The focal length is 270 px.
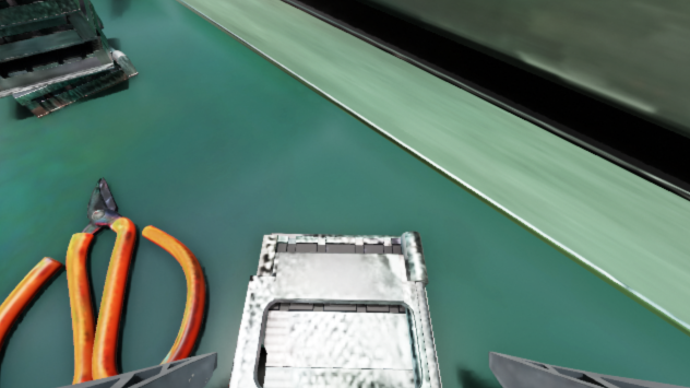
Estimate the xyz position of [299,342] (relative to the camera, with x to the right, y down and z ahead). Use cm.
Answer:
(-1.8, 5.9, 10.7)

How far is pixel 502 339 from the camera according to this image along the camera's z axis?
4.69 inches

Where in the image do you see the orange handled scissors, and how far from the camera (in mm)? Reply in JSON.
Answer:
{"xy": [98, 355], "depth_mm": 102}

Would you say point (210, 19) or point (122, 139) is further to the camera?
point (210, 19)

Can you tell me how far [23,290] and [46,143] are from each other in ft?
0.37

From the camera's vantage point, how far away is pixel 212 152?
17.7 centimetres

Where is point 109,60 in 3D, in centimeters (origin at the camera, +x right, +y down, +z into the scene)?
(-17.5, -9.8, 19.8)

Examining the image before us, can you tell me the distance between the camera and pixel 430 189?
165 millimetres

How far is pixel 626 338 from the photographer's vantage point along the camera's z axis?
0.12 metres

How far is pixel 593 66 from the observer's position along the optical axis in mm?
174

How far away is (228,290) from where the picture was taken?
0.13 meters

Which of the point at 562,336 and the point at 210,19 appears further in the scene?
the point at 210,19

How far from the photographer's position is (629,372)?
0.11 m

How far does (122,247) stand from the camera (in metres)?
0.13

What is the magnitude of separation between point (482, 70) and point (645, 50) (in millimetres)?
105

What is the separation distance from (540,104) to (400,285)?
0.20 meters

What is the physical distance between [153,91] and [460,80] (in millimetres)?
250

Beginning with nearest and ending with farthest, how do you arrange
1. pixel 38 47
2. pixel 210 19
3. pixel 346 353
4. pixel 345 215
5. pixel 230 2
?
pixel 346 353, pixel 345 215, pixel 38 47, pixel 210 19, pixel 230 2
